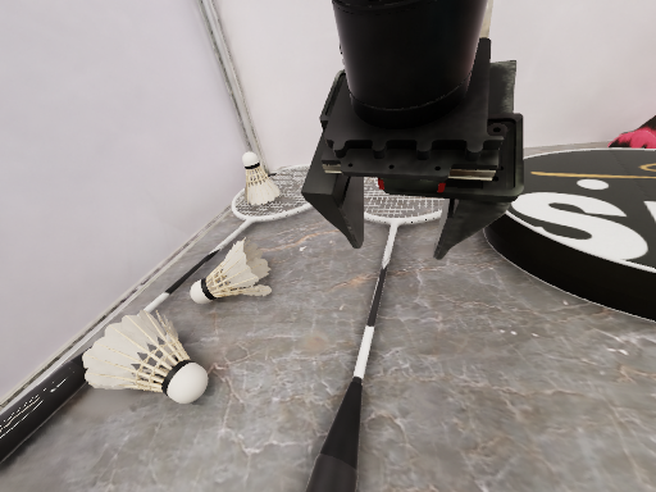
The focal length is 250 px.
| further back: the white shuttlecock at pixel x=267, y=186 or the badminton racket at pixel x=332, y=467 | The white shuttlecock. |
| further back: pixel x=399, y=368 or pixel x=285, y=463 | Pixel x=399, y=368. |
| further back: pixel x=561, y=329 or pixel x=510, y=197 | Pixel x=561, y=329. |
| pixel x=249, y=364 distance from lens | 210 mm. |
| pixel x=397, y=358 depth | 193 mm. |
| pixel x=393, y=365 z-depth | 188 mm. |
